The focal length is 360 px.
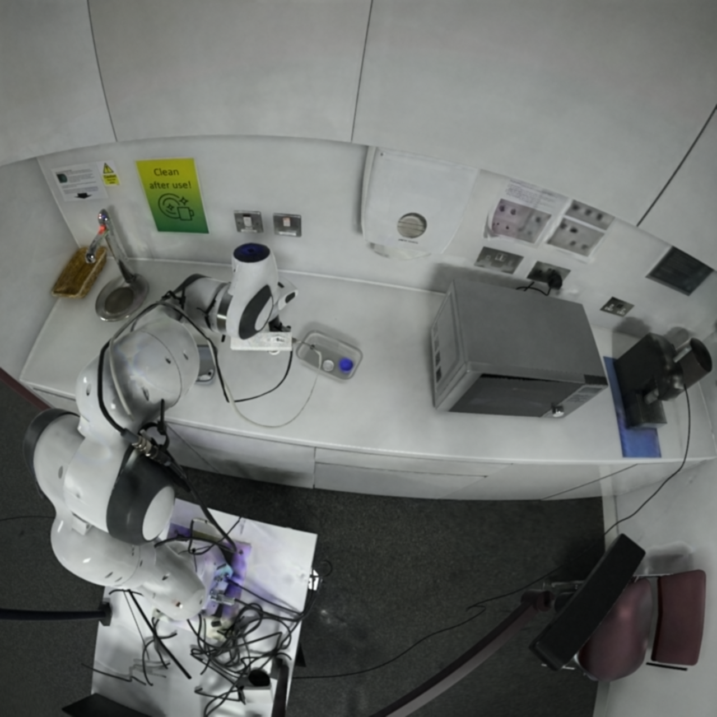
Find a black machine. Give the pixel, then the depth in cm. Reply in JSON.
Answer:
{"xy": [645, 371], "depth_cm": 98.6}

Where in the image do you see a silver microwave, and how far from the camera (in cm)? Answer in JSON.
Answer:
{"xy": [487, 324], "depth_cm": 84.3}

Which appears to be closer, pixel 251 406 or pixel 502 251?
pixel 251 406

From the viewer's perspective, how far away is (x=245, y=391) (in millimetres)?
951

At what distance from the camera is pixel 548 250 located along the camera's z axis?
979 mm

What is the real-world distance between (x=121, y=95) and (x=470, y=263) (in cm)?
103.7

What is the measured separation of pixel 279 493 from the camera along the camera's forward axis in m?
1.65

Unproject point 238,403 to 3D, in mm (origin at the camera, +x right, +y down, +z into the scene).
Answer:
(-327, 121, 931)

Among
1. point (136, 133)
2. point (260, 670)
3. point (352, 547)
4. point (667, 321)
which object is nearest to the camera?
point (136, 133)

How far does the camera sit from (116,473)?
29.0 centimetres

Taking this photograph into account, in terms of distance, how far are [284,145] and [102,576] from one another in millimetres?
945

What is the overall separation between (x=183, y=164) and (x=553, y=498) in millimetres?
2170

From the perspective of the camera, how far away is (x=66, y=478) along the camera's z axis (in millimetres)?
271

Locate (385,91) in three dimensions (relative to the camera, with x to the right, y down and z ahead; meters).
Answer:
(0.040, -0.394, 0.423)

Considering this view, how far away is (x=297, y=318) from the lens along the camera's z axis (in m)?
1.09

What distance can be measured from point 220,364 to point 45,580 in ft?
5.90

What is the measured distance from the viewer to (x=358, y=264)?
3.724 feet

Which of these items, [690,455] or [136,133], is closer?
[136,133]

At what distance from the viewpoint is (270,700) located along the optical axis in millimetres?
618
